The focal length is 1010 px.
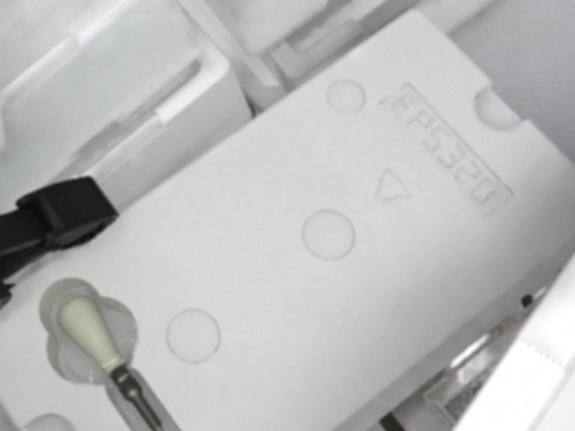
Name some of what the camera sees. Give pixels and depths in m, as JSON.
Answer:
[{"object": "white foam insert", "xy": [288, 228], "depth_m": 0.558}]

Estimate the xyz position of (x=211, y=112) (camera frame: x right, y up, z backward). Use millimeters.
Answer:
(-48, 66, -638)

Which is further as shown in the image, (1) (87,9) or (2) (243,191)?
(2) (243,191)

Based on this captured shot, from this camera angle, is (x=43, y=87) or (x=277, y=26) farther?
(x=277, y=26)

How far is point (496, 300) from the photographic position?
1.791 ft

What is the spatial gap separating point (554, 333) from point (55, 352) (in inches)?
14.68

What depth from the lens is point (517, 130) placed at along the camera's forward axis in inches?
22.76

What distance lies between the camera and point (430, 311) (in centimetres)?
54.1

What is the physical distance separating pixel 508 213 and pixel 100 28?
0.795ft

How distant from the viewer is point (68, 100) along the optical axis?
53.6cm

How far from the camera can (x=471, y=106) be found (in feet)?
1.915

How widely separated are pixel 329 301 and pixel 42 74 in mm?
192

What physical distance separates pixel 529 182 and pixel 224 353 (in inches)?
7.64

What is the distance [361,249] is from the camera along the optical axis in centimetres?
55.3

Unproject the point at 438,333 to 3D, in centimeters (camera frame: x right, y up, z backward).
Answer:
(7.9, -6.2, -53.7)

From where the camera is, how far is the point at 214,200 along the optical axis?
564 millimetres

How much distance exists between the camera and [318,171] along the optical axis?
57.0 centimetres

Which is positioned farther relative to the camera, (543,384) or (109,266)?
(109,266)
